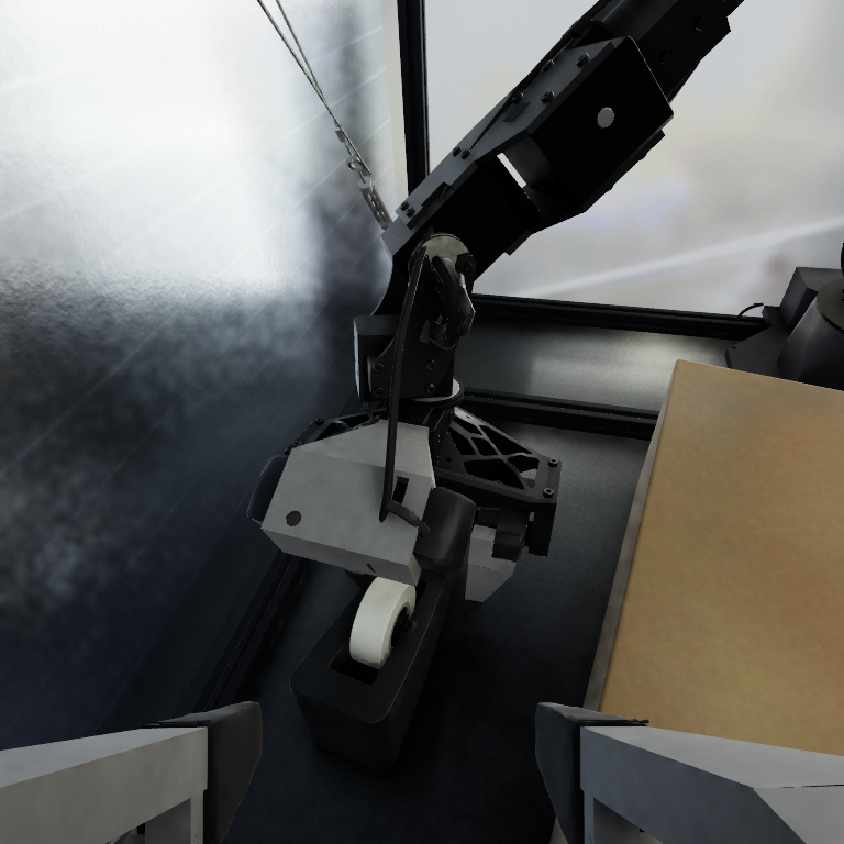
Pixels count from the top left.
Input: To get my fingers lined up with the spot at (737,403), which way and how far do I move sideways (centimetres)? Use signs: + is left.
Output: -18.8
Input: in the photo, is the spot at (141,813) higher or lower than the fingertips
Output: lower
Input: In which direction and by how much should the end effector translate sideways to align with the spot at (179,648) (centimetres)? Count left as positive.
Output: 14.0
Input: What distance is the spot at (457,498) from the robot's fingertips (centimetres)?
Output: 8.9
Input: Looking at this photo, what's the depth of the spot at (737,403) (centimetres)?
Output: 31.8
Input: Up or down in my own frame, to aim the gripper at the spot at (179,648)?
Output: down
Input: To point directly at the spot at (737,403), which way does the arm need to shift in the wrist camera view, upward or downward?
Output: up
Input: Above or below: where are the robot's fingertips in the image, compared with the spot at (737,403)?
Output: below
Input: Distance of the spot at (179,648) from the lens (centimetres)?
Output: 32.9
